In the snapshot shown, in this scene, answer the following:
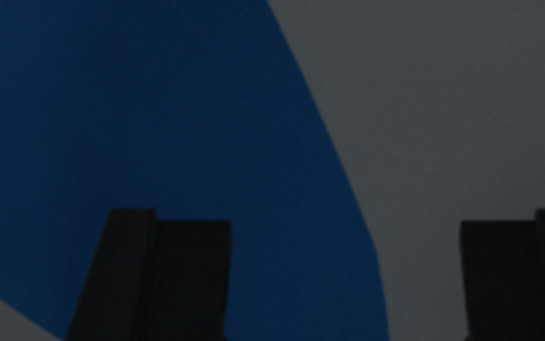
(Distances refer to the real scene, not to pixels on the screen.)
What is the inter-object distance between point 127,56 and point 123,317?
0.361ft

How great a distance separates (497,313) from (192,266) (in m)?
0.029

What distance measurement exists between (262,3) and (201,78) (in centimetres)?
2.1

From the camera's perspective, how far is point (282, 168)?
0.225 m

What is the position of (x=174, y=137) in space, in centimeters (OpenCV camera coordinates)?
(-1.6, -0.5, 24.1)

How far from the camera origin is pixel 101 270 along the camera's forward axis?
0.140 metres

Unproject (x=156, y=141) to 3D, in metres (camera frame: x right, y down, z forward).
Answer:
(-0.019, -0.005, 0.245)

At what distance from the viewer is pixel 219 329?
0.134 metres

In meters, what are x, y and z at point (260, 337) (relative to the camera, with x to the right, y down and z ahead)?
(-0.002, 0.028, 0.249)

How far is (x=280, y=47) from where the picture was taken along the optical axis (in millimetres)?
215

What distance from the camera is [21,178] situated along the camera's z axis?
281 millimetres

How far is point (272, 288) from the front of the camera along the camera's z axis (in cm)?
24.1

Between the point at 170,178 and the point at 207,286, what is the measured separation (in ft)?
0.357

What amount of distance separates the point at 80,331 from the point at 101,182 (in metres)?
0.130

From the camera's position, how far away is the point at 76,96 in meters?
0.256

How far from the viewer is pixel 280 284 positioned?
9.42 inches

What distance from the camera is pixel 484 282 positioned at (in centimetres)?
13.9
